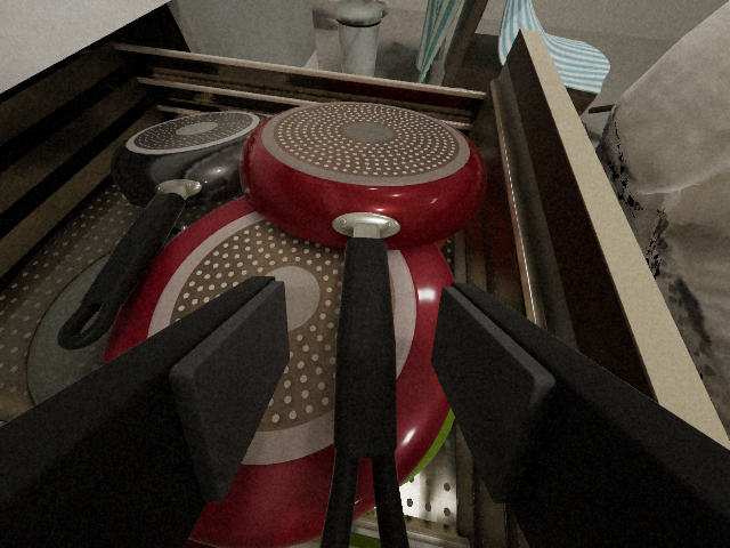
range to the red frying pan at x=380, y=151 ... 19.8 centimeters.
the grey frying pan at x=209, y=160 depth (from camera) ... 24.2 centimeters.
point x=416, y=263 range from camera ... 17.2 centimeters.
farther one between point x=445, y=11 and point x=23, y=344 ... Point x=445, y=11.
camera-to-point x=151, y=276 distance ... 17.5 centimeters.
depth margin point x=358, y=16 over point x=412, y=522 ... 101.0 centimeters.
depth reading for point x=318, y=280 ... 16.6 centimeters.
